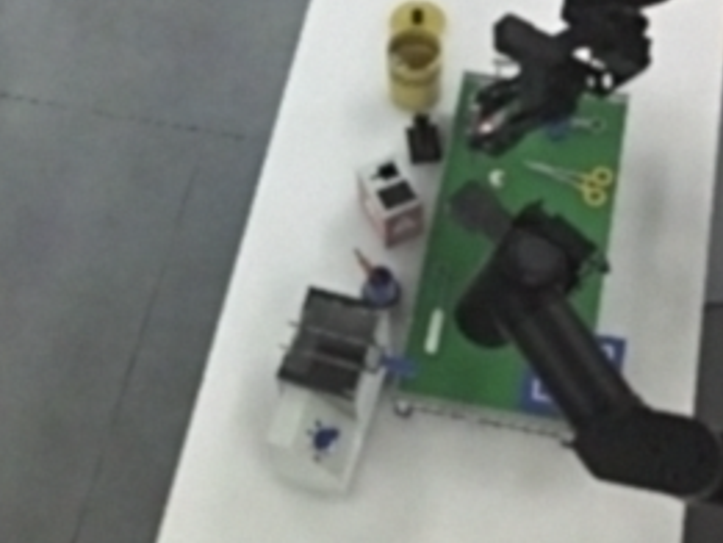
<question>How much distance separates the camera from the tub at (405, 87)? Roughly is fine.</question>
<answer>7 feet</answer>
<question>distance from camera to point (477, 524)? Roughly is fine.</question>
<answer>6 feet</answer>
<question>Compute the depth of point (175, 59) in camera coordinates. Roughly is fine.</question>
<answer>10 feet</answer>
